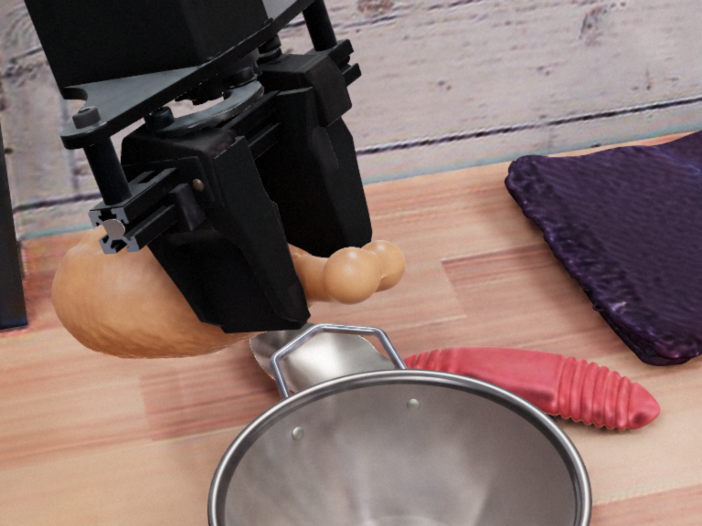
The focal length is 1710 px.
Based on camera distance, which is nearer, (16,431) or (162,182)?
(162,182)

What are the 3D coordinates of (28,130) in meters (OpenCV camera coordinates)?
(-0.106, -0.044, 0.566)

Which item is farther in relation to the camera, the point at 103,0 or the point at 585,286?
the point at 585,286

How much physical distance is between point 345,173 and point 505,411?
0.309ft

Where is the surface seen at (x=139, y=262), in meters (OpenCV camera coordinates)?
(-0.051, 0.000, 0.413)

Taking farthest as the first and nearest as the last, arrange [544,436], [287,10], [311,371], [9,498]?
[311,371], [9,498], [544,436], [287,10]

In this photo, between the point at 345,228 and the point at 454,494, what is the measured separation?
10.3cm

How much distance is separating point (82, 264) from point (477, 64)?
217 mm

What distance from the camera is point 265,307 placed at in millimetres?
399

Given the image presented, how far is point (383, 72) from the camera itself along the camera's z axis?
58.4 centimetres

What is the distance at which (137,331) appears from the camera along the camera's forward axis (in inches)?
16.30

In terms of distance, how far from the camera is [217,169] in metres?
0.374

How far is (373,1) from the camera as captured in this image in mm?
567

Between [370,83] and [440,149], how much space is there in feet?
0.132

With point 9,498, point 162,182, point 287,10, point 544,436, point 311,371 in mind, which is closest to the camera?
point 162,182

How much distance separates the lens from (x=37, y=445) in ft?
1.672

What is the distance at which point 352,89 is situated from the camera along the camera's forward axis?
58.5 cm

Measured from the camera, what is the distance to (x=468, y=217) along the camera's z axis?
59.3 centimetres

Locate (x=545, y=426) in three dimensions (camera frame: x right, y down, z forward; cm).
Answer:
(5.3, 4.4, 46.3)

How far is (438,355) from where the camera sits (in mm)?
517

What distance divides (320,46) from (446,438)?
0.122 metres

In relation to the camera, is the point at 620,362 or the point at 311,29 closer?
the point at 311,29

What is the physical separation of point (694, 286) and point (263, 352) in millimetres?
138
